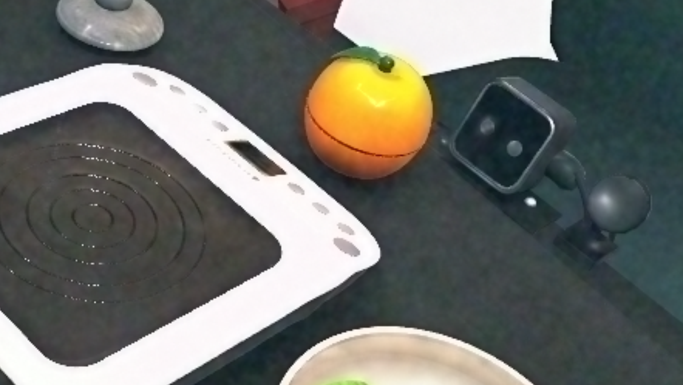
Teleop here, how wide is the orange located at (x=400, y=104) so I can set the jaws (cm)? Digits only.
5.7
